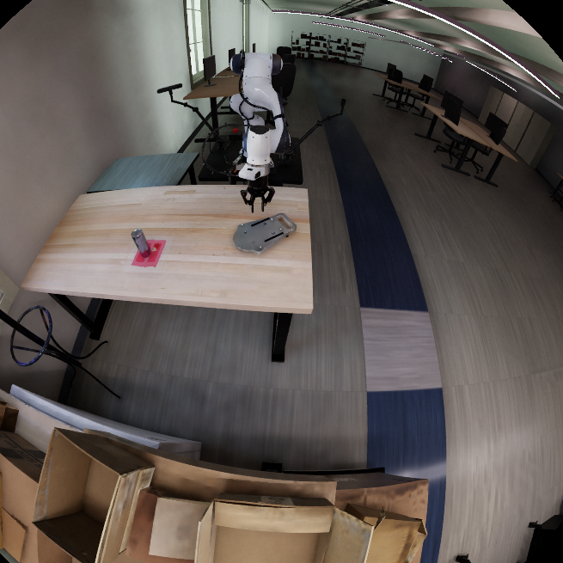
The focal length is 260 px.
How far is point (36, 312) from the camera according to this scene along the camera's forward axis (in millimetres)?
1001

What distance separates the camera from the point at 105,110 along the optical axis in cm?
132.2

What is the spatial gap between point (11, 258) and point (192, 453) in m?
1.396

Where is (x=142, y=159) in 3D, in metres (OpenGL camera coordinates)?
(-1.010, 0.914, -1.561)

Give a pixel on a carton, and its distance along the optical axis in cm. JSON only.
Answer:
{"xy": [85, 509], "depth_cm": 34.7}

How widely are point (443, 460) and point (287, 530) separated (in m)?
1.486

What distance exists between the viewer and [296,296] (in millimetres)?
954

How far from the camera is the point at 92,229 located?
1114 mm

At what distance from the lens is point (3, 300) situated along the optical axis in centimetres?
74.7

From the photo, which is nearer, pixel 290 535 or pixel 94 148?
pixel 290 535

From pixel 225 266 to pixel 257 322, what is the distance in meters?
0.753

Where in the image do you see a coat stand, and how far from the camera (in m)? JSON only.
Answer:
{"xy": [15, 324], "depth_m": 0.670}

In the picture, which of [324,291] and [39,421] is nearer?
[39,421]

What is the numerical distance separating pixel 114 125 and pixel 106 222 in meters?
1.073

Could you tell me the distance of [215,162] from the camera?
1.445 metres

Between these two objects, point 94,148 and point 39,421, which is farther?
point 94,148

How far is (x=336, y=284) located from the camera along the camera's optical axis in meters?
1.907

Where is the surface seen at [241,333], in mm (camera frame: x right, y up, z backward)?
(-260, -339, -1630)

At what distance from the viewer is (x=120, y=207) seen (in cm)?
121.5
